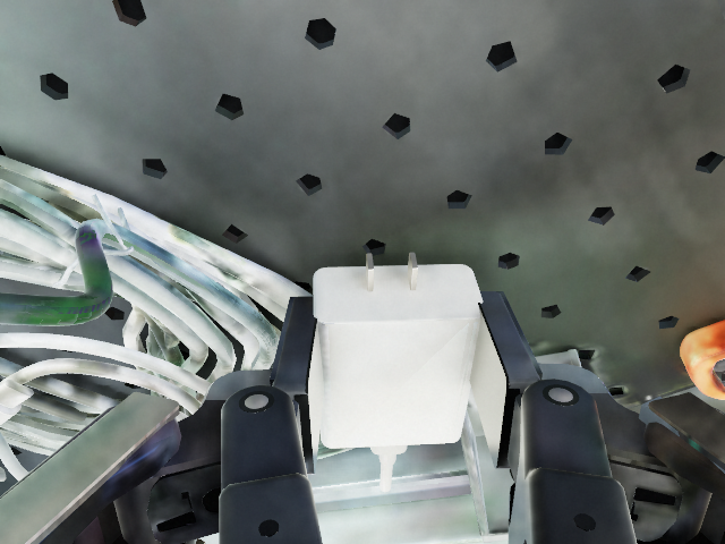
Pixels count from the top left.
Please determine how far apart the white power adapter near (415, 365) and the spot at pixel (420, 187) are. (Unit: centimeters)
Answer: 4.2
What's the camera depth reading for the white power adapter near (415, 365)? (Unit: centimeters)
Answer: 13.7
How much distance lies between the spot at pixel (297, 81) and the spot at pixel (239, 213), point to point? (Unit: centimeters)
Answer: 3.9
